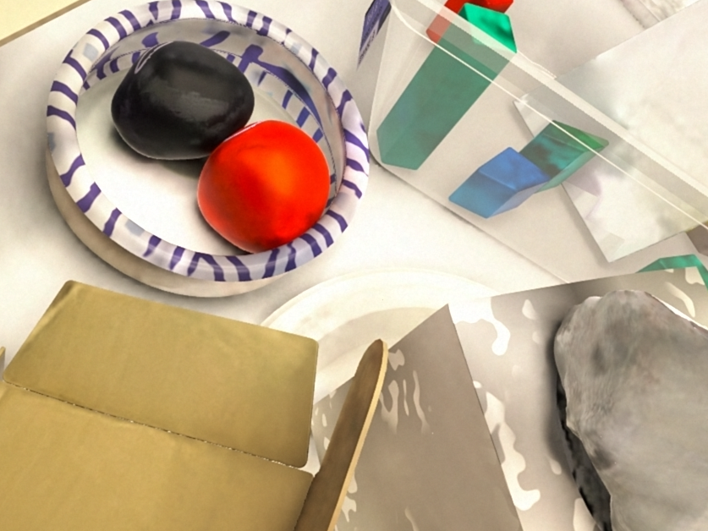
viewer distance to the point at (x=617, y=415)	19.6 centimetres.
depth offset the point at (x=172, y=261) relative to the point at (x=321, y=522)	11.4 centimetres.
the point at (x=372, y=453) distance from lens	29.1 centimetres.
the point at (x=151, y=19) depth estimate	34.8 centimetres.
